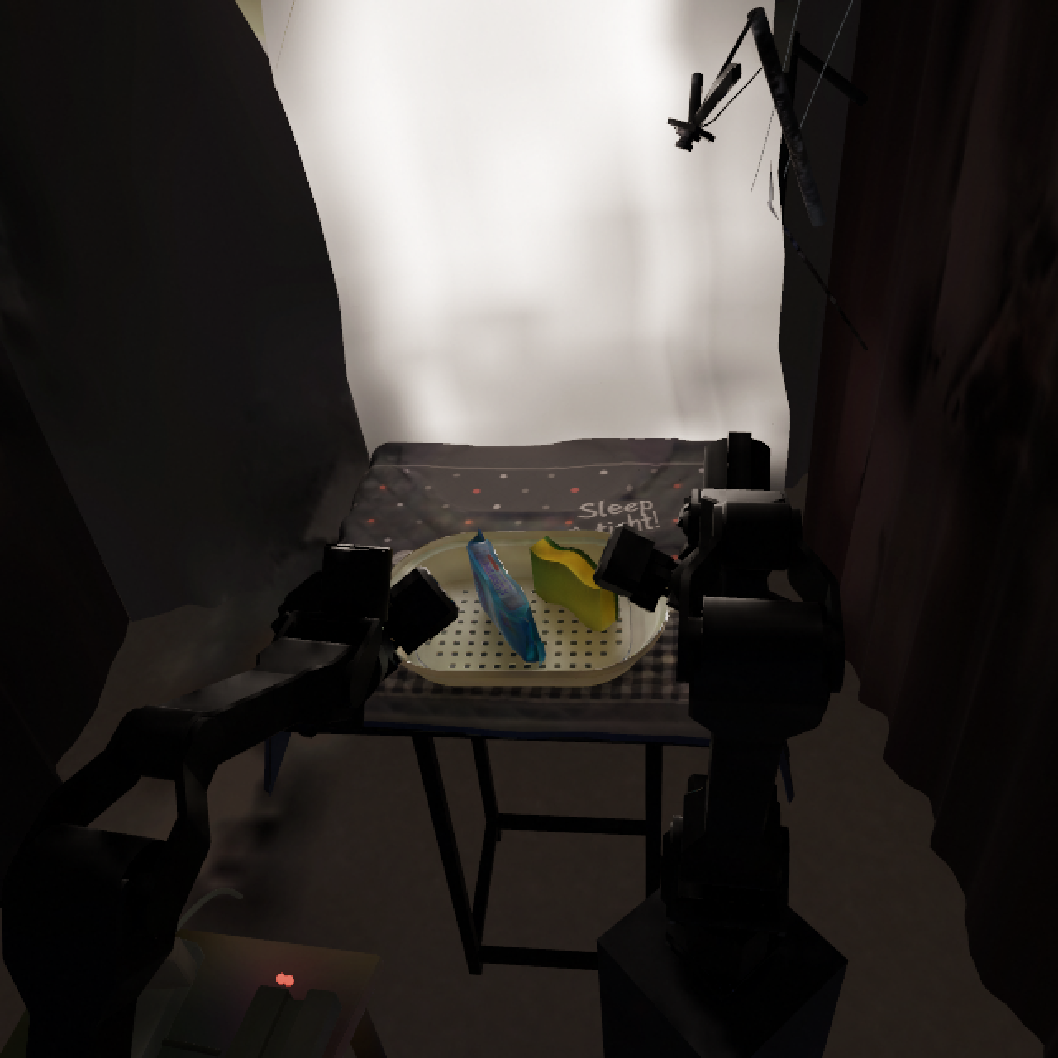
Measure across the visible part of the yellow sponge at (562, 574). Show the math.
Real span ≈ 12.0 cm
Edge pixels: (533, 545), (611, 624)
Apparent span = √((611 − 533)² + (624 − 545)²) = 111 px
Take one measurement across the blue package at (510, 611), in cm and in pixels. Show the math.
Real span ≈ 15.1 cm
Edge pixels: (466, 545), (543, 659)
Apparent span = √((543 − 466)² + (659 − 545)²) = 138 px
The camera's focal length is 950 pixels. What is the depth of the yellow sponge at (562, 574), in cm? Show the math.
Distance from the camera = focal length × real span ÷ apparent span = 950 × 12.0 ÷ 111 = 102.7 cm
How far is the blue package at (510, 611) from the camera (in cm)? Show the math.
Distance from the camera = focal length × real span ÷ apparent span = 950 × 15.1 ÷ 138 = 103.9 cm
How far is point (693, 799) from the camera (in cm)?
67.8
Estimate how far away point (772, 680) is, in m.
0.470
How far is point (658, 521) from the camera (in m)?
1.174
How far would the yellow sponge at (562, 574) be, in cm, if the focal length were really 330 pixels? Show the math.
Distance from the camera = focal length × real span ÷ apparent span = 330 × 12.0 ÷ 111 = 35.7 cm
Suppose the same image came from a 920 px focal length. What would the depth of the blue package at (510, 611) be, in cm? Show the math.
Distance from the camera = focal length × real span ÷ apparent span = 920 × 15.1 ÷ 138 = 100.7 cm
